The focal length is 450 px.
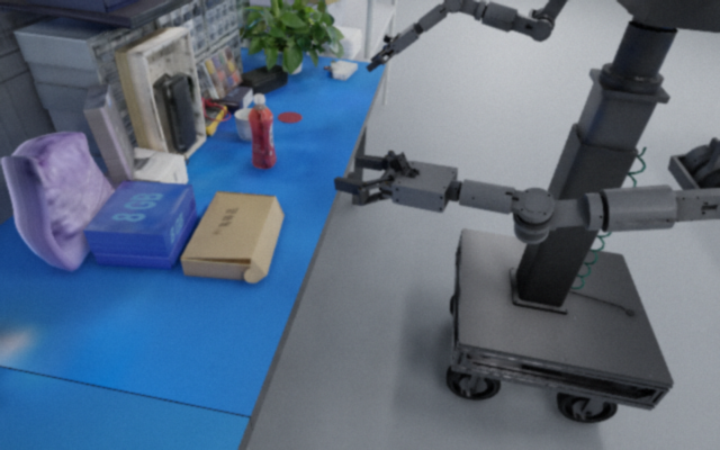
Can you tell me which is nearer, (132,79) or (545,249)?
(132,79)

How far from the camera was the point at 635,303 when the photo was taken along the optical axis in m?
1.525

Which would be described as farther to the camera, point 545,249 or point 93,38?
point 545,249

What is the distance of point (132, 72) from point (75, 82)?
135 millimetres

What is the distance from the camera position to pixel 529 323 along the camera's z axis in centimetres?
142.8

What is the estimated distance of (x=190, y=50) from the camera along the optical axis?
4.252ft

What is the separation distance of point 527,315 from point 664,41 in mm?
842

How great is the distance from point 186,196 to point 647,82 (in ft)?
3.566

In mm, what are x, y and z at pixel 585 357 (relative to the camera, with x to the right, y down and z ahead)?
(665, 390, 1339)

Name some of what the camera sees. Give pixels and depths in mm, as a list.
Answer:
- green potted plant (302, 38): 1766 mm
- purple bag (64, 174): 922 mm
- grey upright box (111, 124): 1028 mm
- yellow multimeter (210, 124): 1479 mm
- brown cardboard box (244, 251): 979 mm
- blue printed box (156, 240): 954 mm

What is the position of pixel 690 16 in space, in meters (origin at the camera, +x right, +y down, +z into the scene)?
(0.621, -0.392, 0.854)

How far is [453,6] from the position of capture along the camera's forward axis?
1462 mm

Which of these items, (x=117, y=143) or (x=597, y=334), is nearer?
(x=117, y=143)

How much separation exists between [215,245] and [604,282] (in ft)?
4.356

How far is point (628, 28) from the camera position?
40.16 inches

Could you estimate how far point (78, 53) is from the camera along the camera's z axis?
3.439 feet

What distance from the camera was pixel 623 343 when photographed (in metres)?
1.388

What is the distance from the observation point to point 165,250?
97.1cm
